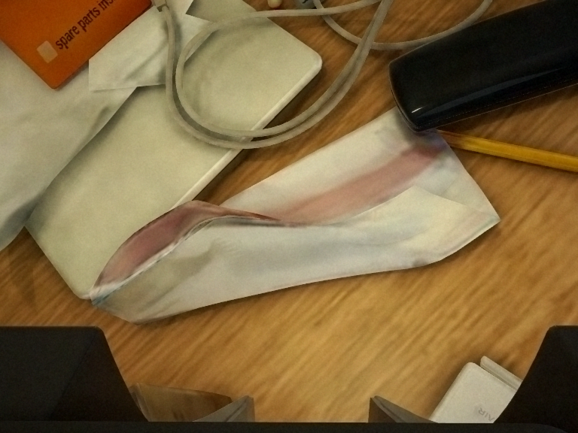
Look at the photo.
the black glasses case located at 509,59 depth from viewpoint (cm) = 30.9
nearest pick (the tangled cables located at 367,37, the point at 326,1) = tangled cables located at 367,37
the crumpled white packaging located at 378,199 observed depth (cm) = 32.7
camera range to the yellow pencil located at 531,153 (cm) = 30.8
